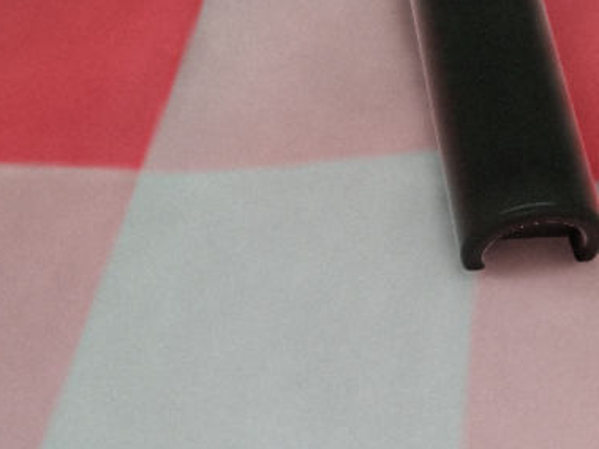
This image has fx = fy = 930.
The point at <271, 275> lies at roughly 10.1 centimetres from the camera.
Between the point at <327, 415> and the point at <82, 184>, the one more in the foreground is the point at <327, 415>.
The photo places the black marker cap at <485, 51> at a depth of 9.5 centimetres.
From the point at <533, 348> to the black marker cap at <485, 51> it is 3.1 centimetres.
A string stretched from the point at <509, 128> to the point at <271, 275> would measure 3.0 centimetres.
